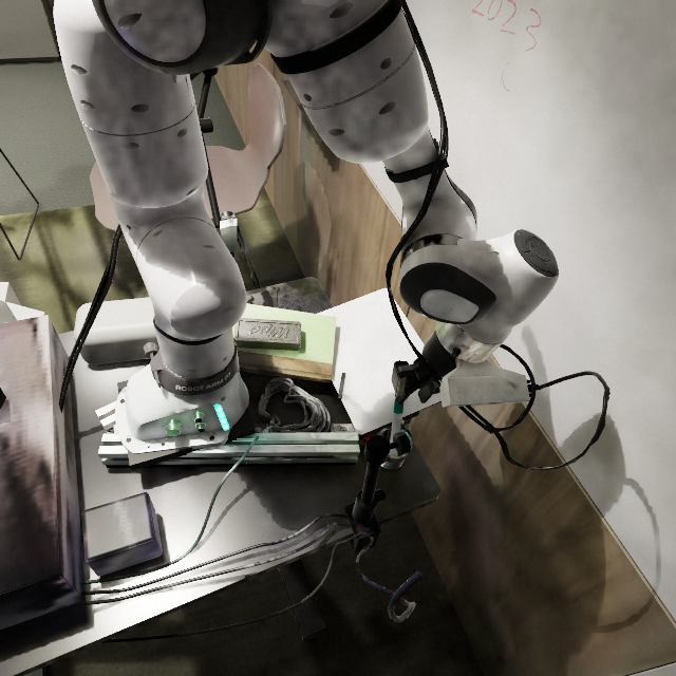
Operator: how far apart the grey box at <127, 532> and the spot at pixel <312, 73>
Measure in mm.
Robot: I'd say 654 millimeters.
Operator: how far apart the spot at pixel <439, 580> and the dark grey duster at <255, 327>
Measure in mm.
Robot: I'd say 1135 millimeters.
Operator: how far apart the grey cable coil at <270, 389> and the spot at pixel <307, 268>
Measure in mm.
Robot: I'd say 1487 millimeters.
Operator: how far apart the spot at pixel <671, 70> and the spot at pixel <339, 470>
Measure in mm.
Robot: I'd say 745 millimeters.
